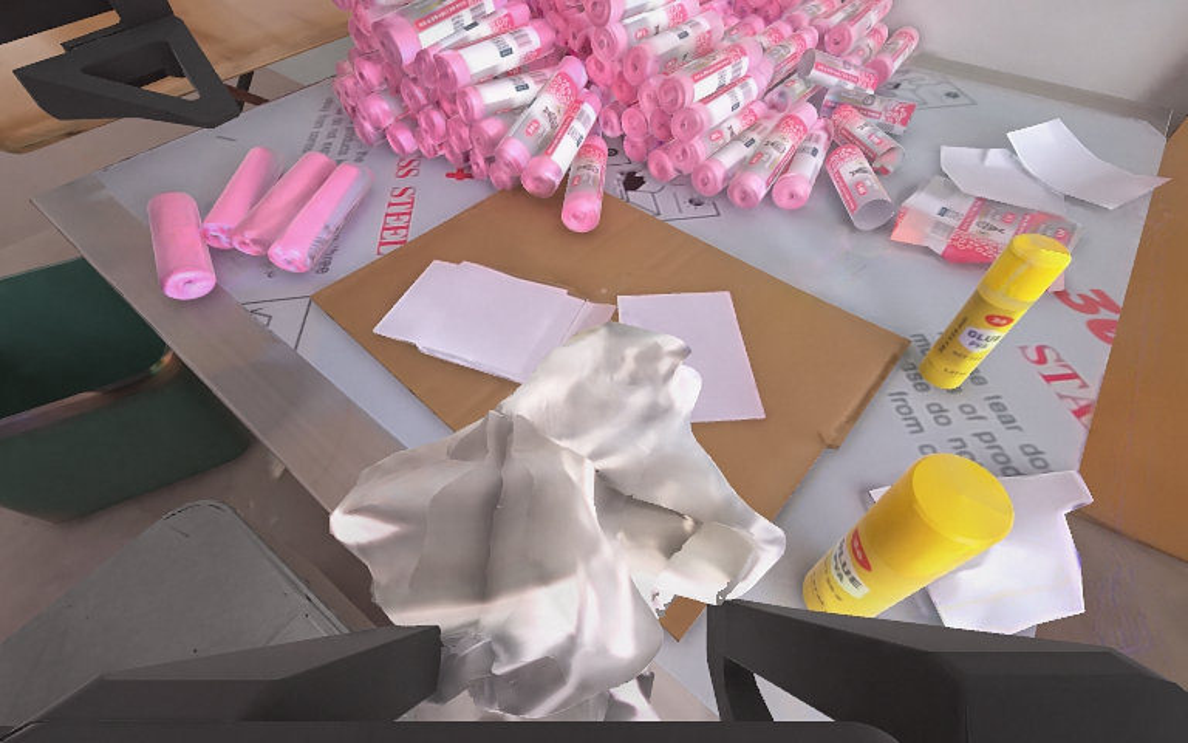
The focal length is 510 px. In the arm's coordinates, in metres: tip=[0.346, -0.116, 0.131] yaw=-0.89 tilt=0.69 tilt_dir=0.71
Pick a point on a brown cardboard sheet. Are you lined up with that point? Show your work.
Brown cardboard sheet: pixel (815, 390)
Spot straight below the gripper: (603, 703)
Error right in the image ≈ 0.130 m
Error up in the image ≈ 0.159 m
Image right, in the arm's axes = (cos(yaw), sin(yaw)) = (cos(-0.89), sin(-0.89)) = (0.629, -0.777)
Image up, in the arm's axes = (-sin(yaw), cos(yaw)) = (0.777, 0.629)
Move = error right · image right + error up · image up = 0.130 · (0.629, -0.777) + 0.159 · (0.777, 0.629) = (0.205, -0.001) m
New position = tip + move = (0.346, -0.116) + (0.205, -0.001) = (0.551, -0.117) m
Length of the move = √(0.205² + (-0.001)²) = 0.205 m
Lined up (within 0.02 m)? 0.205 ≥ 0.02, so no
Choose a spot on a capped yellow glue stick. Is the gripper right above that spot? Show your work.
Capped yellow glue stick: pixel (848, 576)
Spot straight below the gripper: (603, 703)
Error right in the image ≈ 0.095 m
Error up in the image ≈ 0.036 m
Image right, in the arm's axes = (cos(yaw), sin(yaw)) = (cos(-0.89), sin(-0.89)) = (0.629, -0.777)
Image up, in the arm's axes = (-sin(yaw), cos(yaw)) = (0.777, 0.629)
Move = error right · image right + error up · image up = 0.095 · (0.629, -0.777) + 0.036 · (0.777, 0.629) = (0.088, -0.051) m
New position = tip + move = (0.346, -0.116) + (0.088, -0.051) = (0.434, -0.167) m
Length of the move = √(0.088² + (-0.051)²) = 0.102 m
Lined up (within 0.02 m)? 0.102 ≥ 0.02, so no
